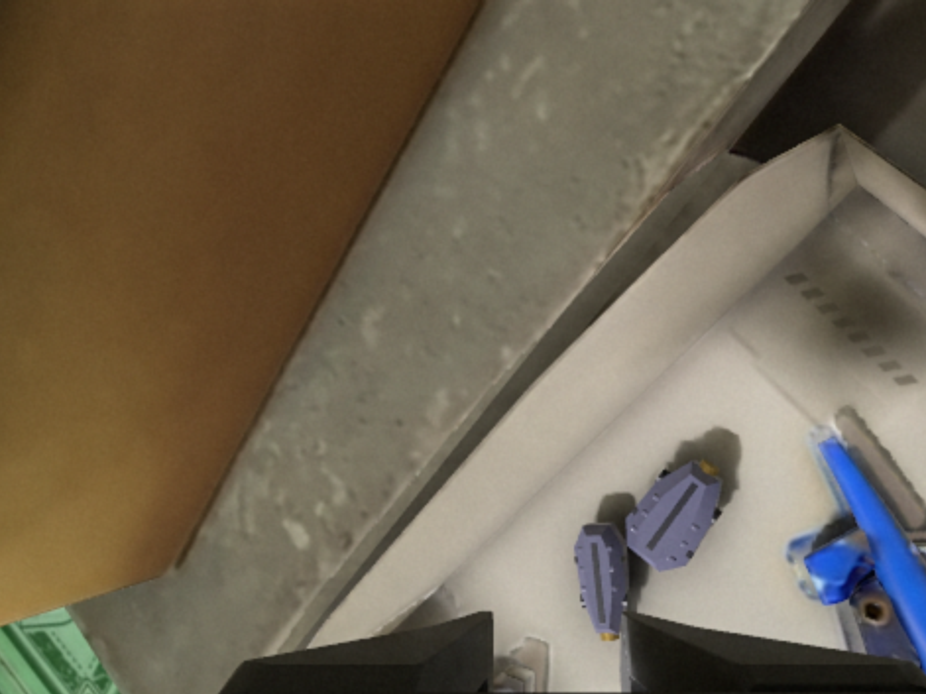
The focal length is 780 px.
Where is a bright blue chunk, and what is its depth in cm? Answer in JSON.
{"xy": [844, 567], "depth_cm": 17.4}
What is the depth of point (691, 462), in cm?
18.7
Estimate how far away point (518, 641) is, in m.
0.21
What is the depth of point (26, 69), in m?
0.12
